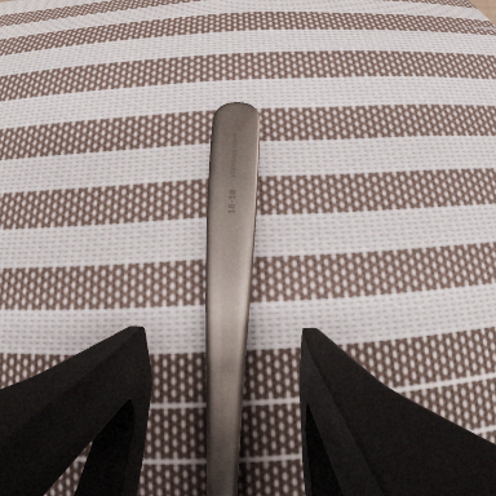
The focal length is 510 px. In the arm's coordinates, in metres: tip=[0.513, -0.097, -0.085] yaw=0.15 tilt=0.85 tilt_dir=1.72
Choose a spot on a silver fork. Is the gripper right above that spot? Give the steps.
Silver fork: pixel (234, 234)
Where the gripper would land: (228, 365)
Error right in the image ≈ 0.001 m
Error up in the image ≈ 0.031 m
Image right, in the arm's axes = (cos(yaw), sin(yaw)) = (cos(0.15), sin(0.15)) = (0.989, 0.149)
Image up, in the arm's axes = (-sin(yaw), cos(yaw)) = (-0.149, 0.989)
Move = error right × image right + error up × image up = 0.001 × (0.989, 0.149) + 0.031 × (-0.149, 0.989) = (-0.004, 0.031) m
New position = tip + move = (0.513, -0.097) + (-0.004, 0.031) = (0.509, -0.066) m
Distance to move = √((-0.004)² + 0.031²) = 0.031 m
Lined up (within 0.02 m)? 0.031 ≥ 0.02, so no
